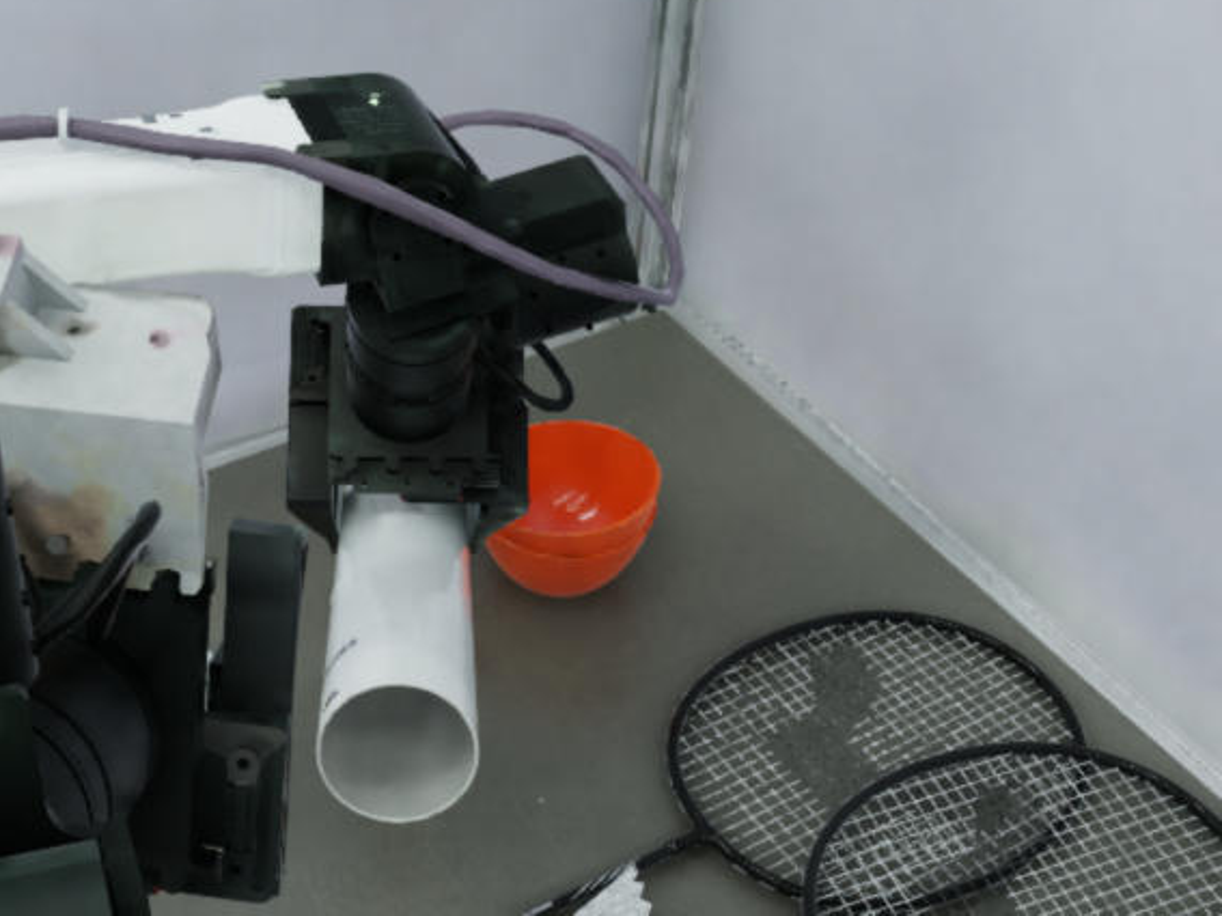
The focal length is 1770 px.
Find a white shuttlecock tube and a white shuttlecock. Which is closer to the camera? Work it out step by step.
White shuttlecock tube: pixel (419, 677), depth ≈ 69.1 cm
White shuttlecock: pixel (619, 893), depth ≈ 89.1 cm
Comparison: 69.1 < 89.1
Answer: white shuttlecock tube
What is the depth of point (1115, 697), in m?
1.085
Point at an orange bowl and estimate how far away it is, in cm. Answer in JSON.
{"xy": [585, 578], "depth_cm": 107.8}
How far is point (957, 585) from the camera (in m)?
1.134
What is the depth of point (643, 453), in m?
1.109
